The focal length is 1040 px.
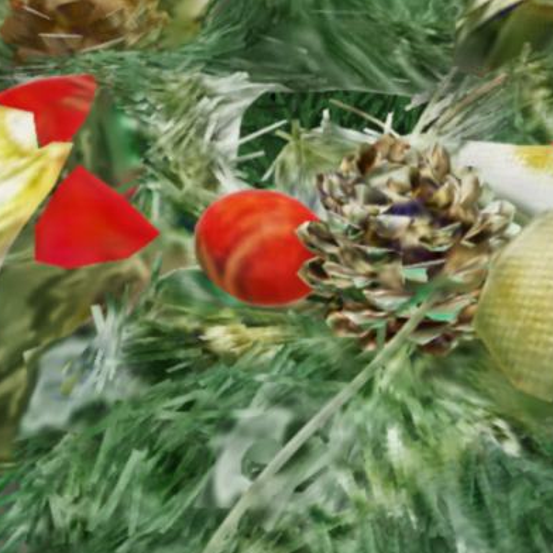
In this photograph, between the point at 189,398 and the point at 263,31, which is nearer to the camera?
the point at 189,398

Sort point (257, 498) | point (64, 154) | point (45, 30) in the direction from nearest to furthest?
point (257, 498), point (64, 154), point (45, 30)

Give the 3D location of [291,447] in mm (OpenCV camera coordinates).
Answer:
(2, 26, 155)

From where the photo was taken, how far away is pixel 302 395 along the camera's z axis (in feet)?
0.58

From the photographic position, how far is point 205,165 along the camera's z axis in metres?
0.23

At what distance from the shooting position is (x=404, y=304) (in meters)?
0.17

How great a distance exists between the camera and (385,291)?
0.17 metres

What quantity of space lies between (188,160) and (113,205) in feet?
0.11

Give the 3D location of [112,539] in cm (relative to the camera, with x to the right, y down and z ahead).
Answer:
(-2.7, 4.3, 17.1)

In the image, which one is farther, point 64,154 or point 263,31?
point 263,31

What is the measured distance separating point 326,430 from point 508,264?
4.1 cm

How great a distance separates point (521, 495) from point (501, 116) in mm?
112

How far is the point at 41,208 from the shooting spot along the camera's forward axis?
24.4 cm

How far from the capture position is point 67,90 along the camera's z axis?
0.23 meters

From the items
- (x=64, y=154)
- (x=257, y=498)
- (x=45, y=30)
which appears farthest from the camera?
(x=45, y=30)

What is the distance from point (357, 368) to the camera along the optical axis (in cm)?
18.1

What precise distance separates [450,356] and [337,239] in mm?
30

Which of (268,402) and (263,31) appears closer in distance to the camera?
(268,402)

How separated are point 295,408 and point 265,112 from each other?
6.18 inches

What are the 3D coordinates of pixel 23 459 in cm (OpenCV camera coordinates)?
(-4.9, 3.5, 20.1)

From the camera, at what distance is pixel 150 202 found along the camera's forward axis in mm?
228

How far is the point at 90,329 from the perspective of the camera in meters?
0.19

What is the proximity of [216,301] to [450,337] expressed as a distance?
0.04 metres
